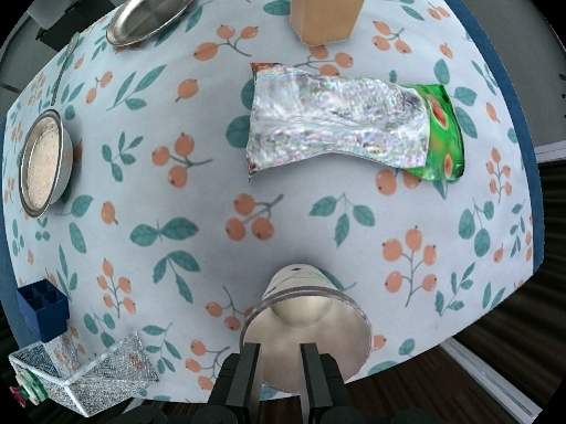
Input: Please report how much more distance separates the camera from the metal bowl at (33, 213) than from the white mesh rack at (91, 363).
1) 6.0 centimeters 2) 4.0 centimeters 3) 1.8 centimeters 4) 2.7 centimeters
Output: 2
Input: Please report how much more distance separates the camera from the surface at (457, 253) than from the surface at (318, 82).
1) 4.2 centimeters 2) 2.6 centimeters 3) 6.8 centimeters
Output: 1
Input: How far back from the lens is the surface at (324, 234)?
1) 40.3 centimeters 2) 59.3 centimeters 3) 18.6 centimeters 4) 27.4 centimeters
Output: 3
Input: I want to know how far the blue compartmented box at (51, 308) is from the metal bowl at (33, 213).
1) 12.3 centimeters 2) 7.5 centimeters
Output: 1
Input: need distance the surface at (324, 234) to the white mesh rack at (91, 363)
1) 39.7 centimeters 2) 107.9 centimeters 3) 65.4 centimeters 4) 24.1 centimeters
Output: 4
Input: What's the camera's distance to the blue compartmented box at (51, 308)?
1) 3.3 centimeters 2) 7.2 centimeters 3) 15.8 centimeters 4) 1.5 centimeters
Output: 3
